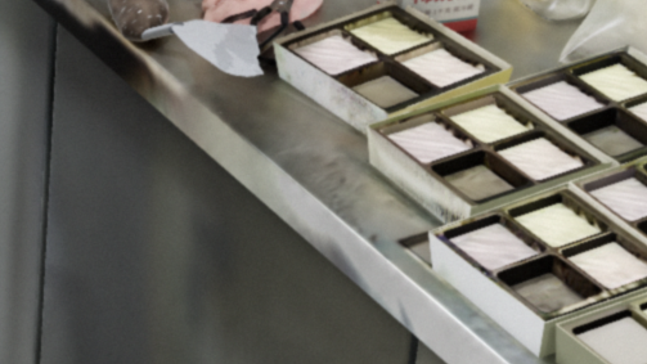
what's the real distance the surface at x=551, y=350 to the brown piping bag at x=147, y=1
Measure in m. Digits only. 0.67
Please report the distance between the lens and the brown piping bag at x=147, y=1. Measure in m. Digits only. 2.96
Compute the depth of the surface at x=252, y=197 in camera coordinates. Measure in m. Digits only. 2.86
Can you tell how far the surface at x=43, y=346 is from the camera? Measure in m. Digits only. 3.35
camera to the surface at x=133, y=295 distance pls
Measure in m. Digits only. 3.13
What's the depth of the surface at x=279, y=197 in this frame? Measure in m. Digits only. 2.79
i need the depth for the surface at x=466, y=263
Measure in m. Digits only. 2.59
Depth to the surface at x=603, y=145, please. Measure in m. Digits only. 2.83
